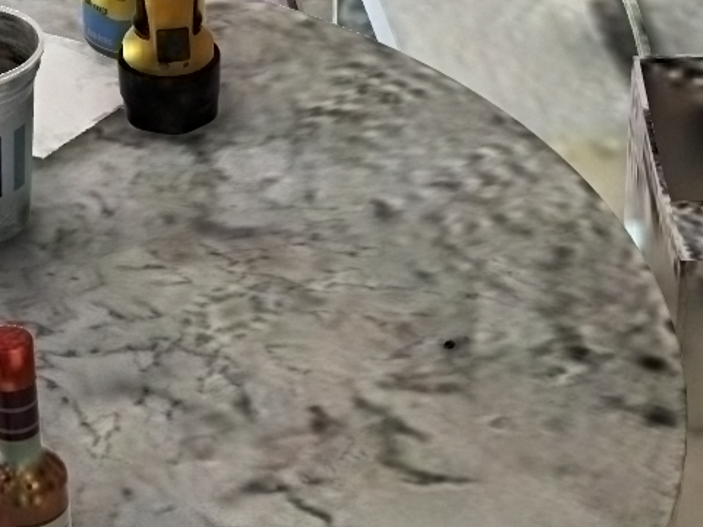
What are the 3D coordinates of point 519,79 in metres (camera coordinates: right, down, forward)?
(0.125, -0.137, 2.515)

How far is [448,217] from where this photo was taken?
2.104 metres

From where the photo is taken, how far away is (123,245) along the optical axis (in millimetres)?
2076

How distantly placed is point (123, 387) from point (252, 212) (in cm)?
20.0

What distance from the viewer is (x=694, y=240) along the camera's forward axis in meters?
2.090

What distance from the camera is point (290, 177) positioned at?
7.029 ft

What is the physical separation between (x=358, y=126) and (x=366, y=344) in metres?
0.249

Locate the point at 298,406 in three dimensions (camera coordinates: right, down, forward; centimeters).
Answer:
(-3.1, 8.2, 193.5)

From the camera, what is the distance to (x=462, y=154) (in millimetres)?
2167

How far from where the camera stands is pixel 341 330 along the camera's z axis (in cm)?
200.0

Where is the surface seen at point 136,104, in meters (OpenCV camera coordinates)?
(-0.138, -0.102, 2.177)

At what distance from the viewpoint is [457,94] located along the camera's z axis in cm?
223.0

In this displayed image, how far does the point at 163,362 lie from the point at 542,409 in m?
0.224

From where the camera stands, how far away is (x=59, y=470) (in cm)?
171.7

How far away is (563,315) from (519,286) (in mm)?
40

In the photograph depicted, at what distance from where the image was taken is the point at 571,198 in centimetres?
212.3

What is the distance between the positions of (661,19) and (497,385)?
70.6 centimetres
